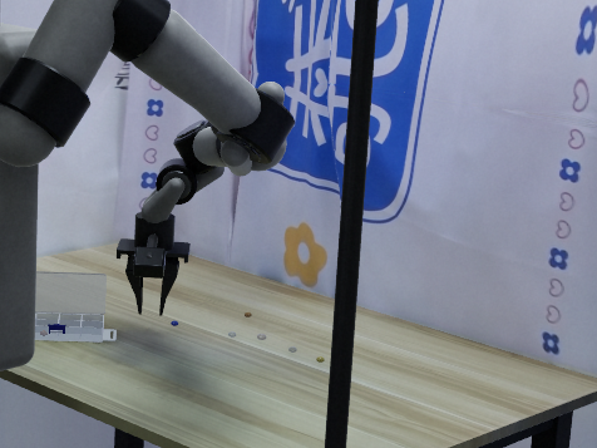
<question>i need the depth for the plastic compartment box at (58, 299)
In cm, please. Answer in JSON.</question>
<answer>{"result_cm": 226}</answer>
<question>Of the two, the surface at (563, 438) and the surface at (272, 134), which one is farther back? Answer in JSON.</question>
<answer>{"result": "surface at (563, 438)"}</answer>
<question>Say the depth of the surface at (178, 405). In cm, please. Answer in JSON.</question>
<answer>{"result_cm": 197}</answer>
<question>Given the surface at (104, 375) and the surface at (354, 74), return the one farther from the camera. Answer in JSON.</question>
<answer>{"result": "surface at (104, 375)"}</answer>
